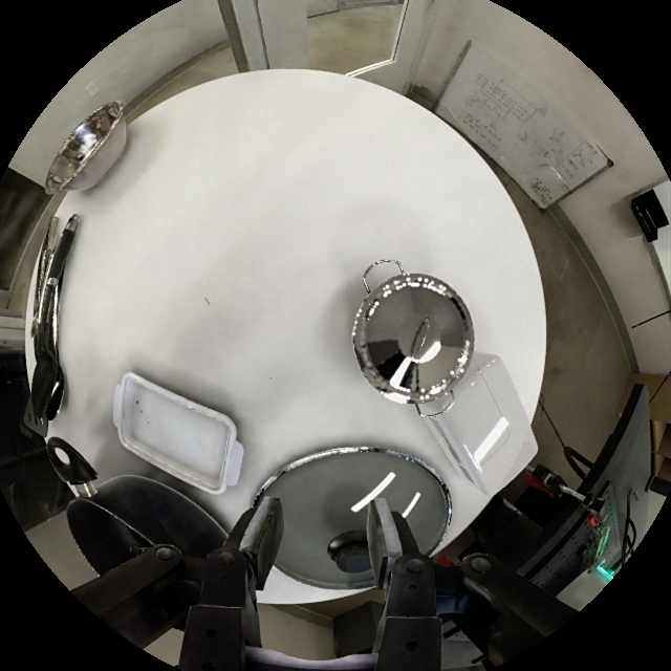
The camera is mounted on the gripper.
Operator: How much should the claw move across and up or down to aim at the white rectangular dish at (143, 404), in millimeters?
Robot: Left: 226 millimetres; up: 1 millimetre.
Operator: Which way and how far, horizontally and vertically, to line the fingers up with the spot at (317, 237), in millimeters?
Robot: Left: 14 millimetres; up: 187 millimetres.
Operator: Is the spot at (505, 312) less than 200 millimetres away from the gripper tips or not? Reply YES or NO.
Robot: NO.
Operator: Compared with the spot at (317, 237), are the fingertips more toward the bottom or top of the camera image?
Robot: The fingertips are nearer the bottom of the camera image than the spot at (317, 237).
